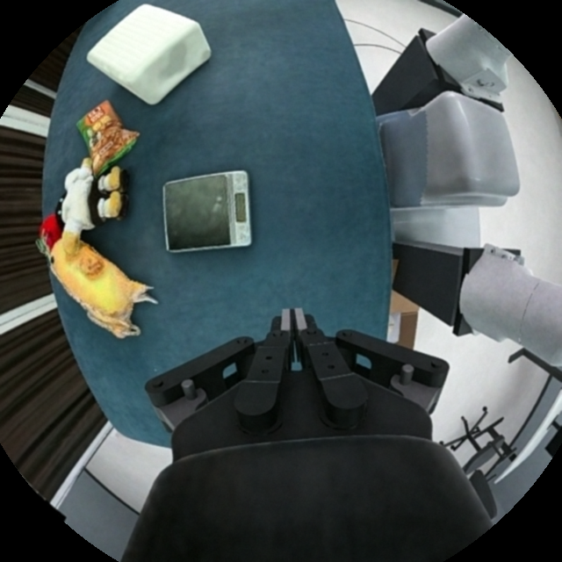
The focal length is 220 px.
Q1. Tool tip moves 29cm along its heading. Still short of the colourful snack bag seen at <103, 134> afterwards? Yes or no?
A1. No

Q2. Tool tip moves 5cm along its heading. Still short of the white container seen at <153, 75> afterwards? Yes or no?
A2. Yes

Q3. Tool tip moves 11cm along its heading. Still short of the digital scale seen at <190, 225> afterwards? Yes or no?
A3. Yes

